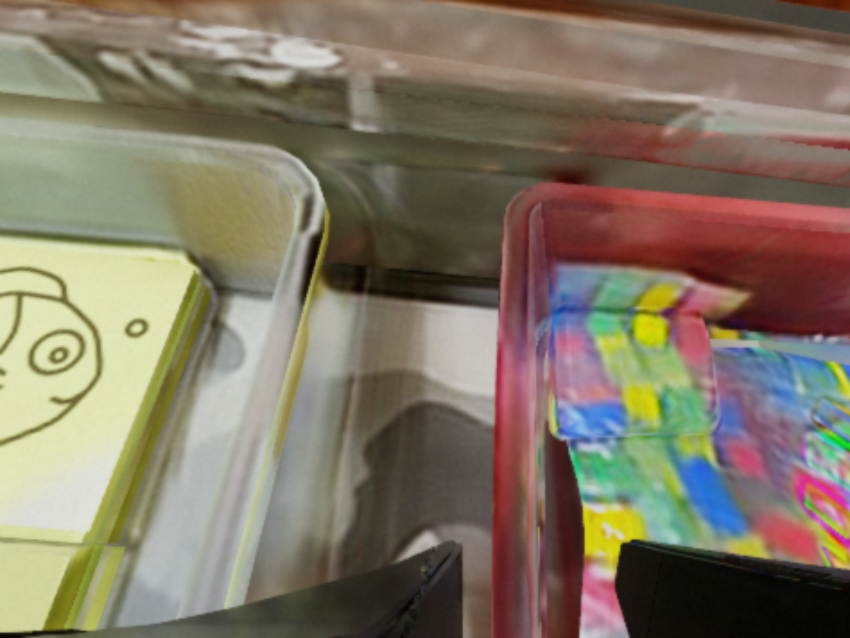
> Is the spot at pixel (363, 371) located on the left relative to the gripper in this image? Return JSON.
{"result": true}
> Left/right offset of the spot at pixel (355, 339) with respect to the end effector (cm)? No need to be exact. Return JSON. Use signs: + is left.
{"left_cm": 5}
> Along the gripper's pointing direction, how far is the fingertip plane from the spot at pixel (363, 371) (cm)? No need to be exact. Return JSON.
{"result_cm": 8}
